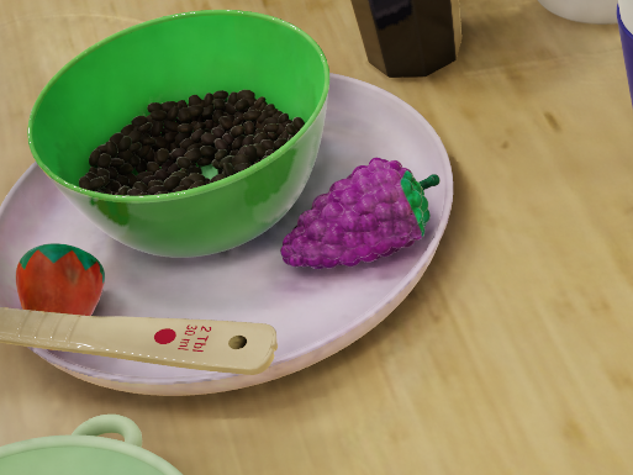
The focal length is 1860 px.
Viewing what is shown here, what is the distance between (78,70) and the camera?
0.998 meters

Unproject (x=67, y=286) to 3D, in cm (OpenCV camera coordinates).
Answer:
(-12.2, 2.4, 91.2)

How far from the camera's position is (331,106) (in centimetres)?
103.0

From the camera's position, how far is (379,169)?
916 mm

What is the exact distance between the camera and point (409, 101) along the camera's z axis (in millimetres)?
1031

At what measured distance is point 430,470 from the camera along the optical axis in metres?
0.822

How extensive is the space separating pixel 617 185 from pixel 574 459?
186mm

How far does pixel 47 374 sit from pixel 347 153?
206mm

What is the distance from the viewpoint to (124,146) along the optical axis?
100.6 centimetres

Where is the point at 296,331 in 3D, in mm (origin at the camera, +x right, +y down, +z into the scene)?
(-10, 46, 902)

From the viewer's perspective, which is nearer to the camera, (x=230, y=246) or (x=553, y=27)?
(x=230, y=246)

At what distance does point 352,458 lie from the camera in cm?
83.6

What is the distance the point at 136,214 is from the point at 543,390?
0.216 m

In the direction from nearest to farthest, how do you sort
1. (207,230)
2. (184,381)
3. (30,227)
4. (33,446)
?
(33,446)
(184,381)
(207,230)
(30,227)

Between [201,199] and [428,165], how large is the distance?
0.138m

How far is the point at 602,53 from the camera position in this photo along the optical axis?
3.386ft

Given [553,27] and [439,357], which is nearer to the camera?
[439,357]

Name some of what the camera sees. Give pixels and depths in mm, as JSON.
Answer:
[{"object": "spoon", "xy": [182, 346], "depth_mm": 821}, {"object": "bright green bowl", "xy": [158, 103], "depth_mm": 1020}, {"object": "purple toy food", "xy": [367, 222], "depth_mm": 906}]
